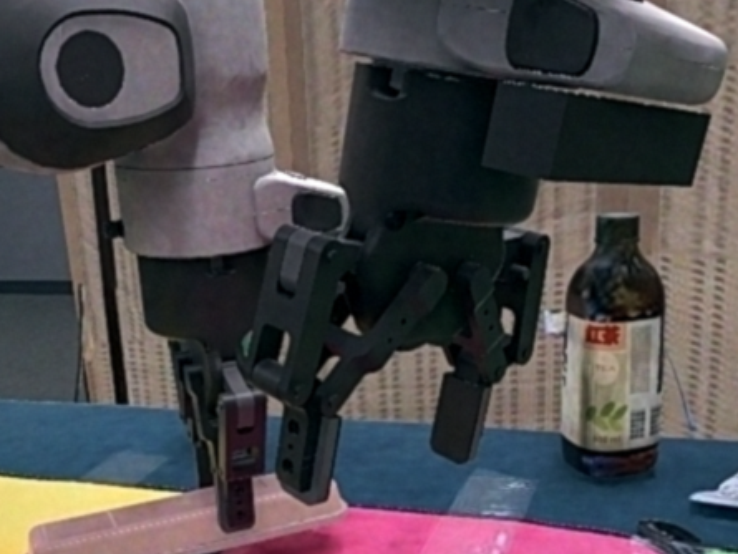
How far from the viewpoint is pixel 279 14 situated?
1.454 metres

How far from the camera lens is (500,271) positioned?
0.423 meters

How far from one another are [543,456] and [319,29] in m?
0.822

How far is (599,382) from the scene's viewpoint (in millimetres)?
706

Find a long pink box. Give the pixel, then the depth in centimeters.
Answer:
(146, 544), 56.5 centimeters

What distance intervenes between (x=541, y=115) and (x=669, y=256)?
91.2 cm

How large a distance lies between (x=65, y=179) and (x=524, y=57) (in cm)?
149.1

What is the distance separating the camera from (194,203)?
0.515 meters

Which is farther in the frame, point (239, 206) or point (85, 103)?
point (239, 206)

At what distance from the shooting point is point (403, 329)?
36.3 cm

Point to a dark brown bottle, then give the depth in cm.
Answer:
[621, 311], 69.6 cm

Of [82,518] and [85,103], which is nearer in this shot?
[85,103]

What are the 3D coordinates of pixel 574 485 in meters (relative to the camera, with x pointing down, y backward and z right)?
(0.155, -0.722, 0.152)

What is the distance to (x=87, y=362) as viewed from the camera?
1.757 m

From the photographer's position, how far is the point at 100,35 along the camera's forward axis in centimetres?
44.4

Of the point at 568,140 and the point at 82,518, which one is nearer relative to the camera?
the point at 568,140

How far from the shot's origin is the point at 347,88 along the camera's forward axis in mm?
1396

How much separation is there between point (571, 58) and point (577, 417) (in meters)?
0.462

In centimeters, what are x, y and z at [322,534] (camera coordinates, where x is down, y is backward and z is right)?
(17.5, -64.8, -3.2)
